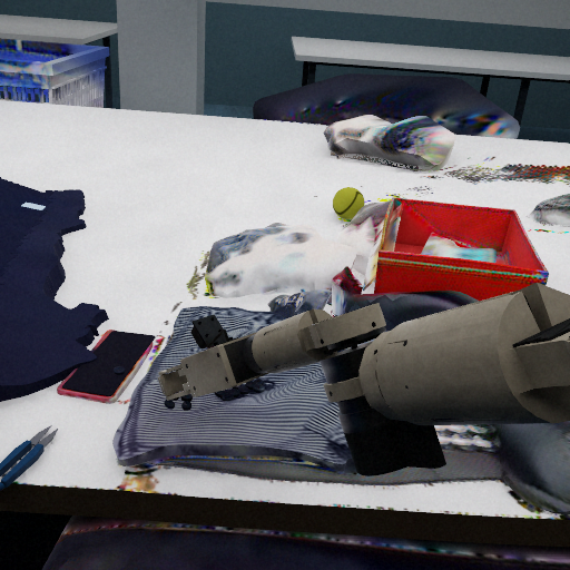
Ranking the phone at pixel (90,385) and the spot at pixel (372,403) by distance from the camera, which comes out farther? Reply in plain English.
Checking the phone at pixel (90,385) against the spot at pixel (372,403), the farther from the camera turns out to be the phone at pixel (90,385).
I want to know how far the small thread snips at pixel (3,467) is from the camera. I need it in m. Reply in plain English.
The small thread snips at pixel (3,467) lie at roughly 0.651 meters from the camera.
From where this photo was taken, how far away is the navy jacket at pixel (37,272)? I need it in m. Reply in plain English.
The distance between the lens and the navy jacket at pixel (37,272) is 0.996 meters.
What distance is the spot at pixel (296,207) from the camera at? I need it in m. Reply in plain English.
The photo places the spot at pixel (296,207) at a depth of 1.485 meters.
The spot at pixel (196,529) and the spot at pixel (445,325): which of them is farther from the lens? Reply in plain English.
Of the spot at pixel (196,529) and the spot at pixel (445,325), the more remote from the camera is the spot at pixel (196,529).
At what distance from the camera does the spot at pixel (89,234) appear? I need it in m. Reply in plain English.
From where the picture was taken, the spot at pixel (89,234) is about 1.249 meters away.
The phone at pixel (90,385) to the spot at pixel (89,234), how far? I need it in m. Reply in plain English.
The straight-line distance between the phone at pixel (90,385) and the spot at pixel (89,234) is 0.536 meters.
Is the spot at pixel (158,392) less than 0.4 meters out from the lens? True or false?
false
